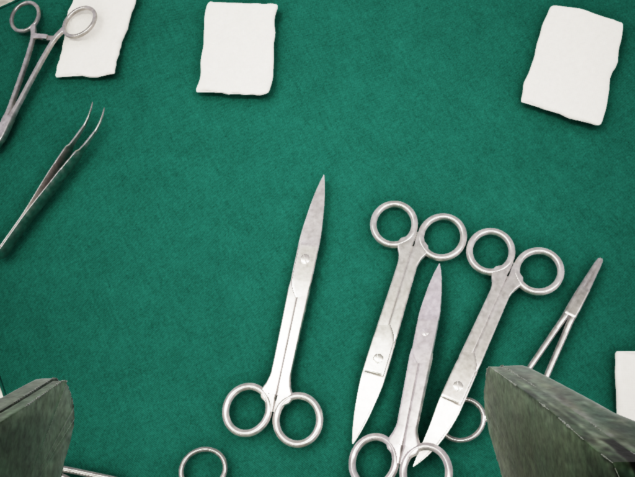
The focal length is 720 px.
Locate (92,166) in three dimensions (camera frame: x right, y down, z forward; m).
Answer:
(-0.143, -0.046, 0.456)

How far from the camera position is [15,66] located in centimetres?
48.9

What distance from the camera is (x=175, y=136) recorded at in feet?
1.50

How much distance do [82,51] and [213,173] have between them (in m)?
0.13

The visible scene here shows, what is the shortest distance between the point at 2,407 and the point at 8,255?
13.65 inches

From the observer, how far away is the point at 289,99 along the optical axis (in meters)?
0.46

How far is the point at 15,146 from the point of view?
0.47 meters

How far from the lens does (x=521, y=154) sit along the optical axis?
16.77 inches

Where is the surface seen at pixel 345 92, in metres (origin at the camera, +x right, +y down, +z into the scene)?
(0.018, -0.092, 0.454)

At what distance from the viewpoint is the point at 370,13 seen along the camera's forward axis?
0.47 m

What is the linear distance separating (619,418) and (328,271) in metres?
0.31

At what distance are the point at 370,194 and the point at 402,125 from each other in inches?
1.97

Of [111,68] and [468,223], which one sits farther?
[111,68]

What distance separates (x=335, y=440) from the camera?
1.251 feet

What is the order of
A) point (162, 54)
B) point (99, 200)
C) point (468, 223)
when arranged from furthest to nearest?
1. point (162, 54)
2. point (99, 200)
3. point (468, 223)

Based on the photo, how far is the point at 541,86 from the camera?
0.43m

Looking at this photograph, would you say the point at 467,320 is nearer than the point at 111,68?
Yes
